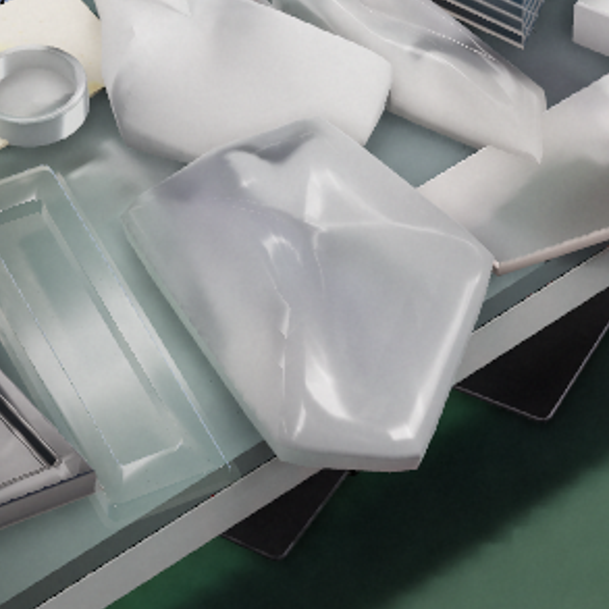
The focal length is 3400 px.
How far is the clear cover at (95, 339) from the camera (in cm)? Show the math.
Physical size ~ 7.9 cm
Edge pixels: (23, 380), (143, 312)
Size in the image = sqrt((143 - 23)**2 + (380 - 312)**2) = 138 px
Depth = focal length * physical size / size in the image = 3400 * 7.9 / 138 = 194.6 cm
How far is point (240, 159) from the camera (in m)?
1.91
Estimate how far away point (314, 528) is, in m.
2.38
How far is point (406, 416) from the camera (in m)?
1.81
